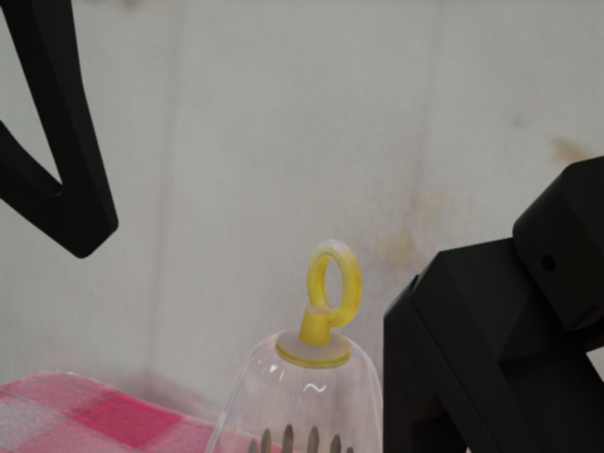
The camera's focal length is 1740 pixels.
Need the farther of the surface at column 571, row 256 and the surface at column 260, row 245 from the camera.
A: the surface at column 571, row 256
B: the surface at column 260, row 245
B

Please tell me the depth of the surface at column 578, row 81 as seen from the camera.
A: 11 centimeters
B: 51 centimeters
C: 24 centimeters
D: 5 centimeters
B

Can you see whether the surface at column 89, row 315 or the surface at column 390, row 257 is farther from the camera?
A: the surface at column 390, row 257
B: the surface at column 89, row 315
B

